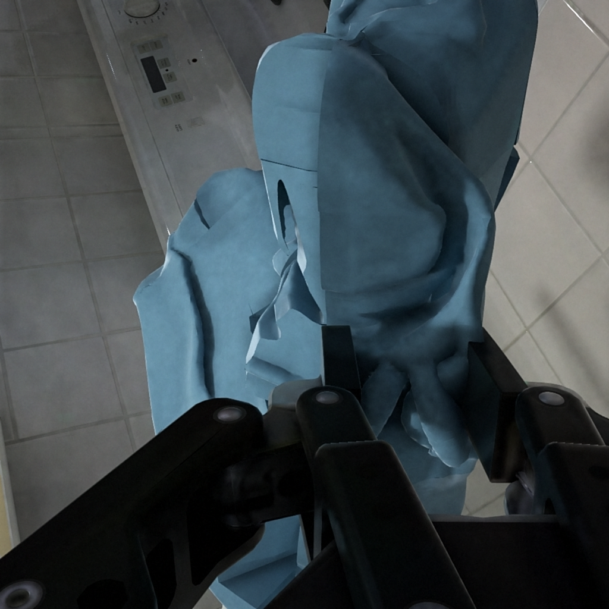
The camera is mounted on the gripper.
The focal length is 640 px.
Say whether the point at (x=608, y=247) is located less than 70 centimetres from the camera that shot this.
Yep

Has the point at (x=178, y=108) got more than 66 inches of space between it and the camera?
Nope

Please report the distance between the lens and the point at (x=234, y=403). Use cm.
Estimated at 11.9 centimetres.

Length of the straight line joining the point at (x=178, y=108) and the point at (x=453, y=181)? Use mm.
Roughly 758 millimetres.

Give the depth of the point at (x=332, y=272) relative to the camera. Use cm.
The depth is 15.4 centimetres.

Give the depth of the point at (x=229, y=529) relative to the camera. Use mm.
118 millimetres, roughly.

